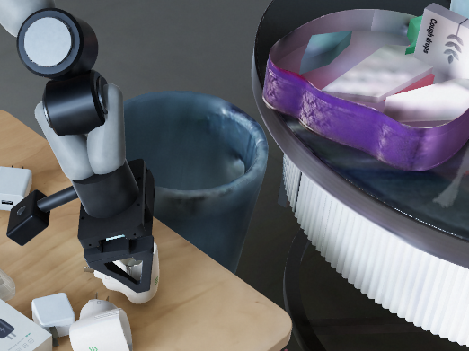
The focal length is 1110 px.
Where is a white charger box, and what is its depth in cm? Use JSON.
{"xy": [20, 346], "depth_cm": 107.1}
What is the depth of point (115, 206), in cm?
106.3
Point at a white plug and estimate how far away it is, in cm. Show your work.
Pixel: (91, 333)
Edges: (69, 330), (129, 321)
Span in the image = sqrt((129 - 69)^2 + (330 - 321)^2) = 61 px
Physical span ≈ 6.2 cm
Distance from the camera = focal length * physical span / span in the image = 1110 * 6.2 / 61 = 112.8 cm
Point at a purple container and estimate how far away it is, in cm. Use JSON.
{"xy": [384, 60], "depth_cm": 133.5}
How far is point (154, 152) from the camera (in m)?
1.698
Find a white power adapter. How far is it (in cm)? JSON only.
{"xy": [9, 184], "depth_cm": 125.7}
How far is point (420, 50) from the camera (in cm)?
133.4
